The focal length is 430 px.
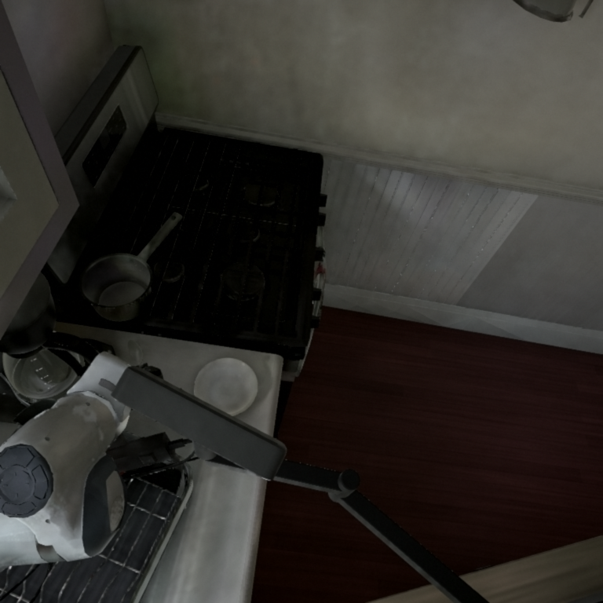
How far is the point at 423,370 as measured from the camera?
2106 mm

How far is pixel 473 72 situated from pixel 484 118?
163 mm

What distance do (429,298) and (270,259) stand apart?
1159 mm

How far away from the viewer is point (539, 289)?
1.981m

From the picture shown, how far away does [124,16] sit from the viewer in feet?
4.065

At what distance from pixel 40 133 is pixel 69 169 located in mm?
488

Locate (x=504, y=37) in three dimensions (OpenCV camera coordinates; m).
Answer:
(0.567, -0.738, 1.189)

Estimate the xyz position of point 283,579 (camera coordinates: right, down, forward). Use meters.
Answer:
(-0.066, 1.001, 1.532)

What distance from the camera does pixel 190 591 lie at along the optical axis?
2.427ft

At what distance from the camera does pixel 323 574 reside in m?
1.559

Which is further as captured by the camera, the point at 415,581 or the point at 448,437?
the point at 448,437

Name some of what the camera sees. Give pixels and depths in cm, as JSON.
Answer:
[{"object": "small saucepan", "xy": [132, 278], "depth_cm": 104.0}, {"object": "black stove grate", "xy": [304, 316], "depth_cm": 105.6}, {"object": "dish rack", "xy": [188, 488], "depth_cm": 72.3}]

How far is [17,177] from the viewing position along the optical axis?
0.448 metres

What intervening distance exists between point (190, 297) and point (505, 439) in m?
1.623

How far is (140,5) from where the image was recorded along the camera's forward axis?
1.210 metres

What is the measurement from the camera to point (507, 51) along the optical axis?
1217 mm

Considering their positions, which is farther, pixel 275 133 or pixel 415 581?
pixel 415 581

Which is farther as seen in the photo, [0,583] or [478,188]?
[478,188]
